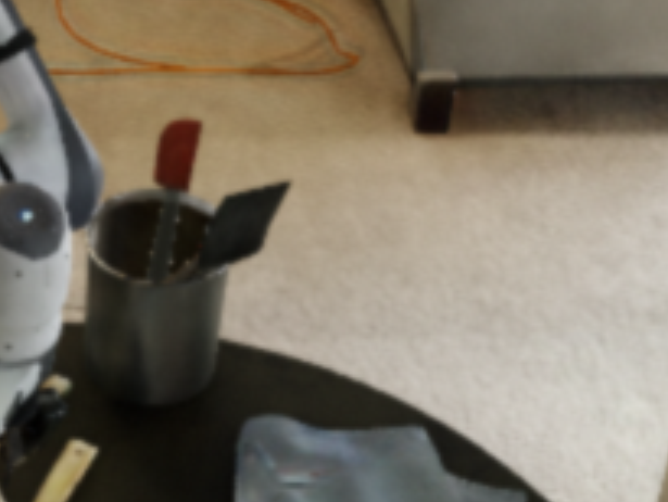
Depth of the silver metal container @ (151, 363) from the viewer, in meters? Close to 2.31 m.
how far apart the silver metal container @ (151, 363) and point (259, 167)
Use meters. About 1.65 m.
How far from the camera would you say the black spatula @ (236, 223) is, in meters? Maybe 2.18 m.
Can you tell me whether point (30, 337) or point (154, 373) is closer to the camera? Point (30, 337), it seems.
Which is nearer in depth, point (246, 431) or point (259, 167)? Point (246, 431) is in front.
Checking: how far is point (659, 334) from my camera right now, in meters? About 3.72 m from the camera.
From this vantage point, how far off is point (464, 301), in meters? Its depth is about 3.73 m.
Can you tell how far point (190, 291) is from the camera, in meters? I'd estimate 2.27 m.
